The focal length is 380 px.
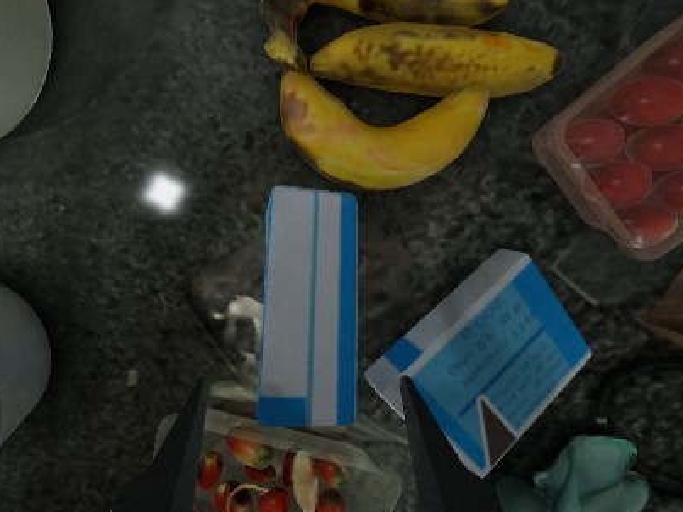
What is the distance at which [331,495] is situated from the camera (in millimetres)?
253

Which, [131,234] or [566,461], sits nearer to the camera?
[131,234]

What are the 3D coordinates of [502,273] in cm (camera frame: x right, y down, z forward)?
(8.9, 0.9, 22.6)

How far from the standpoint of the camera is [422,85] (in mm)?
208

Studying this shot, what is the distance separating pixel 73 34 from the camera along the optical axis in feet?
0.669

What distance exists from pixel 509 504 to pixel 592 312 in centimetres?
13.3

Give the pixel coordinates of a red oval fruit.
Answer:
(331, 500)

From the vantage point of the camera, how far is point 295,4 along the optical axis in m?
0.186

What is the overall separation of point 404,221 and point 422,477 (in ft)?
0.551

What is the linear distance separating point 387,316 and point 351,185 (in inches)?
3.63

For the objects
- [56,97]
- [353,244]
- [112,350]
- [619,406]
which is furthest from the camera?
[619,406]

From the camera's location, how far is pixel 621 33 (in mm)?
242

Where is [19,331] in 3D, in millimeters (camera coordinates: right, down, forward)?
(-192, 44, 204)

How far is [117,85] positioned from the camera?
0.212 metres

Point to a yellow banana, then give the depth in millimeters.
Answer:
(475, 61), 199 millimeters

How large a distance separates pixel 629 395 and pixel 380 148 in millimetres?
246

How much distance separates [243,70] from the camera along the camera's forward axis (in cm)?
21.9

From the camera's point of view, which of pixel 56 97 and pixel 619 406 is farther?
pixel 619 406

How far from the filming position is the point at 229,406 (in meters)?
0.253
